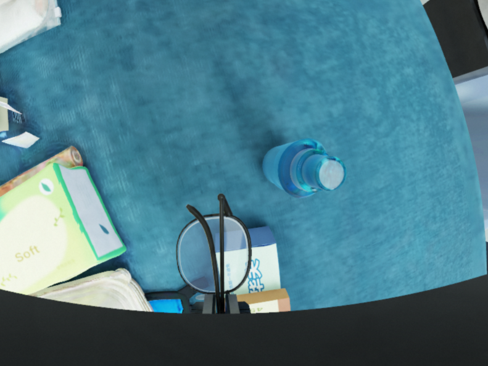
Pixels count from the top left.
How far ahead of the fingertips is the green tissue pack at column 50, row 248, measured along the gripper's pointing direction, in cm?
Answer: 7.0 cm from the fingertips.
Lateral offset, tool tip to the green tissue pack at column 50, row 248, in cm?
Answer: Maybe 15.0 cm left.
